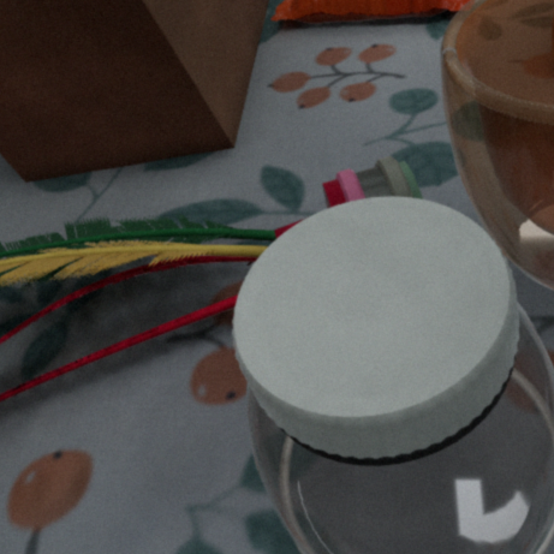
farther from camera: the jar @ (x=480, y=534) or the colourful feather toy @ (x=198, y=254)?
The colourful feather toy, by depth.

farther from camera: point (x=37, y=121) or point (x=196, y=505)?
Point (x=37, y=121), by depth.

farther from camera: point (x=334, y=227) or point (x=35, y=347)?
Point (x=35, y=347), by depth.

farther from camera: point (x=45, y=286) or point (x=233, y=505)?
Point (x=45, y=286), by depth.

In this picture, how far from the camera is point (x=291, y=120) in inches?
It's about 11.6 inches away.

